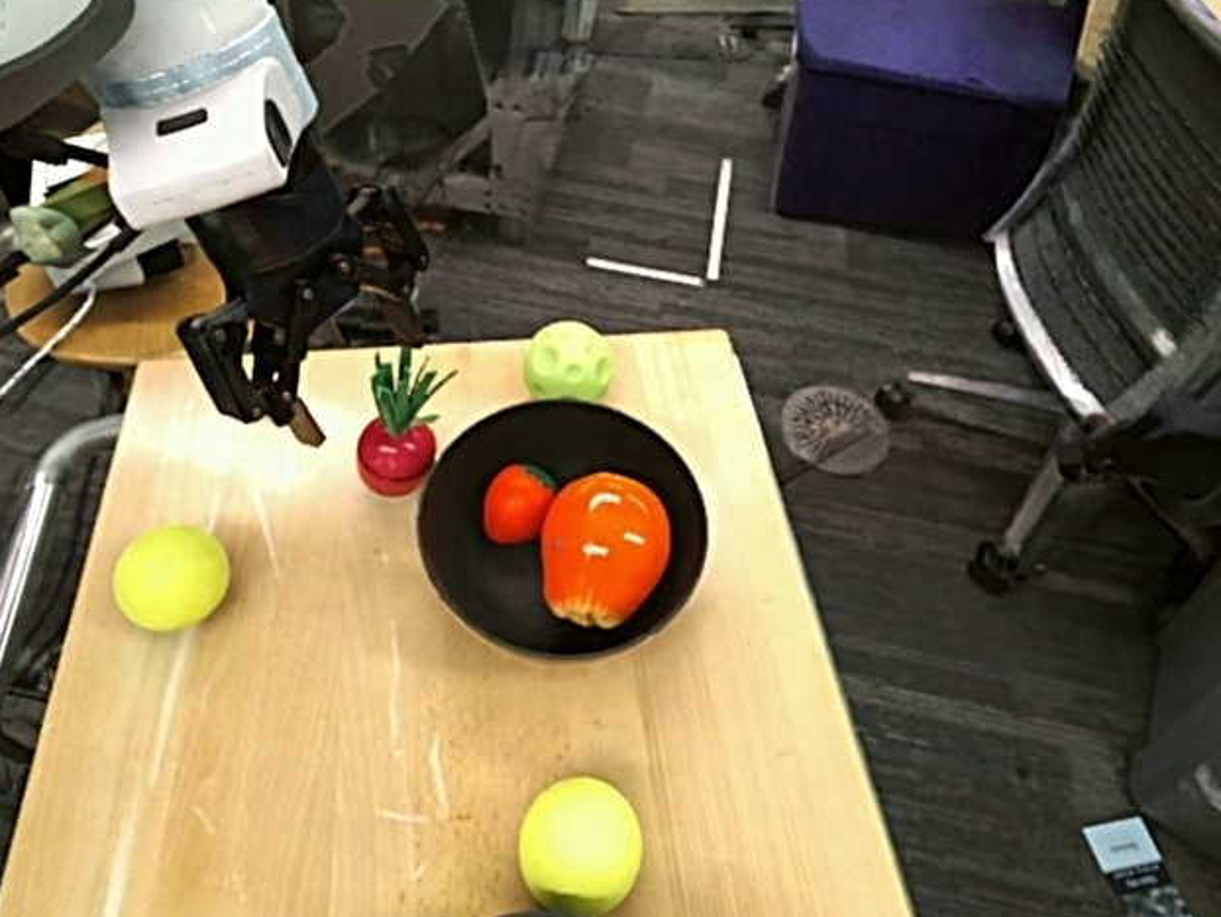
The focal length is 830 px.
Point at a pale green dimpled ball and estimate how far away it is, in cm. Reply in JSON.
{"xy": [574, 360], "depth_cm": 56.8}
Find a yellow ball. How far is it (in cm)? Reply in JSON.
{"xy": [574, 855], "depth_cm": 38.4}
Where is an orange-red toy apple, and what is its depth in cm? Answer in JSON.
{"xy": [629, 550], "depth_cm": 46.8}
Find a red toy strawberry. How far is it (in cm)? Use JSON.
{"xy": [513, 505], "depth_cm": 51.2}
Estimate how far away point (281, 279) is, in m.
0.428
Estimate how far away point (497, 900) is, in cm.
41.9
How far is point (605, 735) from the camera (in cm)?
47.3
